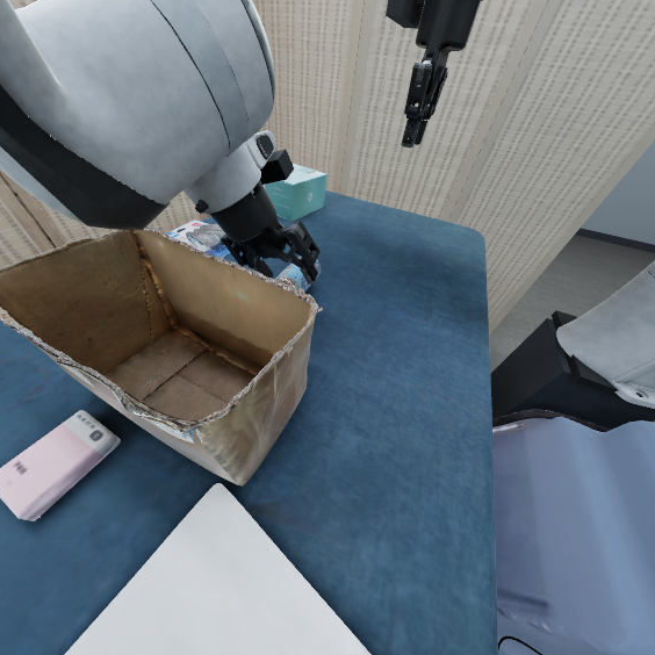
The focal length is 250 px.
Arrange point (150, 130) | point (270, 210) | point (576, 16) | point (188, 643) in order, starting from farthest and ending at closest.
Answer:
point (576, 16)
point (270, 210)
point (188, 643)
point (150, 130)

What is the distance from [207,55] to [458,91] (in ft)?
3.765

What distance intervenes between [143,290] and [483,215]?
132.1 cm

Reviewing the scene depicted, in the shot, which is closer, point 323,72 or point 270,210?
point 270,210

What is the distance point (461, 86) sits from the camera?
0.849m

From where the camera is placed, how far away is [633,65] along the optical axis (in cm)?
73.4

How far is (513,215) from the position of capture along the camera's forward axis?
107.7cm

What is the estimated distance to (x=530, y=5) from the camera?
0.706m

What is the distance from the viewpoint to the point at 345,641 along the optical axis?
185 mm

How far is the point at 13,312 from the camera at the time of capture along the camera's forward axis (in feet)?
0.658

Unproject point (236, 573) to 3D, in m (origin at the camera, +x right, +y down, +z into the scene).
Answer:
(-0.073, 0.188, 0.198)

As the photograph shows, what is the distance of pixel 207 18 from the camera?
0.122 m

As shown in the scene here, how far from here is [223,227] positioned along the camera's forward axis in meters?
0.294

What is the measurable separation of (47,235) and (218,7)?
1.006 m

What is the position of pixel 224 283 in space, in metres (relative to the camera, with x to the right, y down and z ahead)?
(-0.110, -0.049, 0.252)

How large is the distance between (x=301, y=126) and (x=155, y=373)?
1250 mm

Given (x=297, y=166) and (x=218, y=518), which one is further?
(x=297, y=166)

